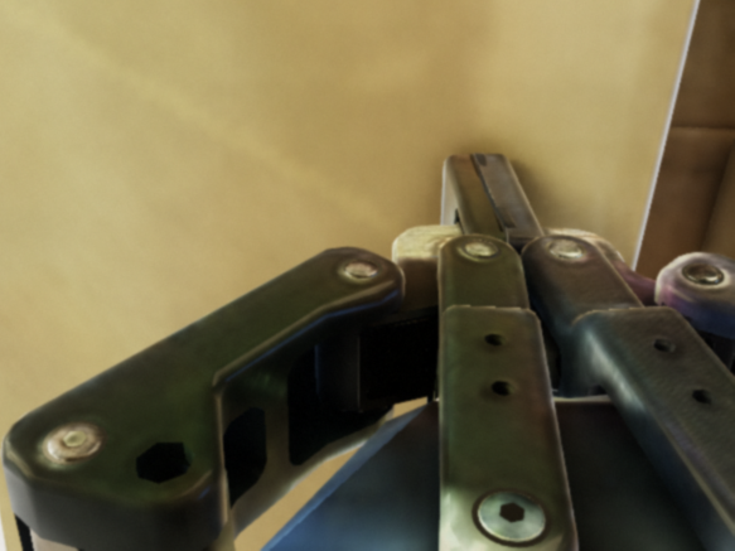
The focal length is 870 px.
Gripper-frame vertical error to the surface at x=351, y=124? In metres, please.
Up by 0.012 metres
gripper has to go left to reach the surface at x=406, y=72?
Yes
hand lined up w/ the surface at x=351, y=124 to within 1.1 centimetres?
No
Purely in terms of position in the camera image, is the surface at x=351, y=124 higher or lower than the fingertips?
Higher
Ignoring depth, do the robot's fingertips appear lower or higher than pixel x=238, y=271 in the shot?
Higher
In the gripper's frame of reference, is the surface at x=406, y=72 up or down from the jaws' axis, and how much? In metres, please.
Up by 0.023 metres
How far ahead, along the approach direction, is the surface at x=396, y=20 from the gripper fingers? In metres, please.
Around 0.009 metres
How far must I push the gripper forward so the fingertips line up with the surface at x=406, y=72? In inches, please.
Around 0.3 inches
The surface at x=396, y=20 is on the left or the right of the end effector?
Left
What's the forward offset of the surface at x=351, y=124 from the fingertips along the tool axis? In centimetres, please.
Around 1.1 centimetres
